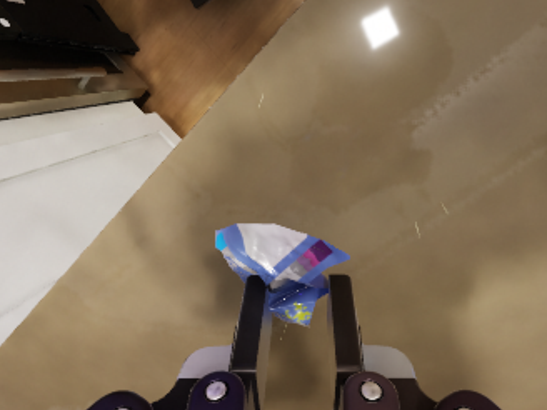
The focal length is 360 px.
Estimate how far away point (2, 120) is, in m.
0.656
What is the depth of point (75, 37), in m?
0.831
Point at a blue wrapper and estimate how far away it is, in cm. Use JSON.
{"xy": [284, 250], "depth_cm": 10.2}
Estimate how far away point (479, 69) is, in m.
0.155
